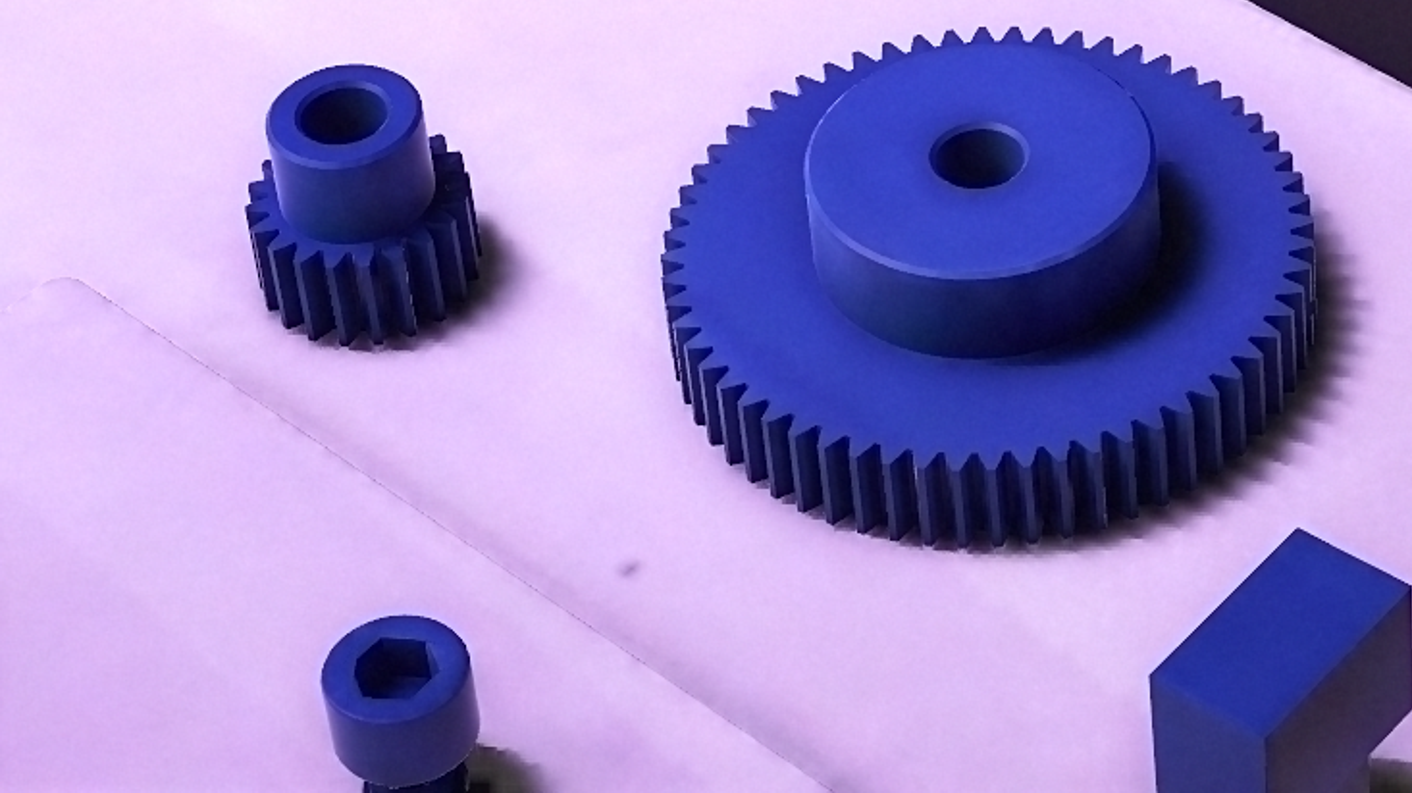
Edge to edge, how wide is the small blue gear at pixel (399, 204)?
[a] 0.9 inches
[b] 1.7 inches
a
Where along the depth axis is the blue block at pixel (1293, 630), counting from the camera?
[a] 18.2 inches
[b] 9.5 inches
a
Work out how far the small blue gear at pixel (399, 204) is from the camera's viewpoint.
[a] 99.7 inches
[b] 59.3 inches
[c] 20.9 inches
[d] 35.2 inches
c
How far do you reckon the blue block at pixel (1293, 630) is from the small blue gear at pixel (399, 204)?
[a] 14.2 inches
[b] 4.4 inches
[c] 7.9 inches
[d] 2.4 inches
b
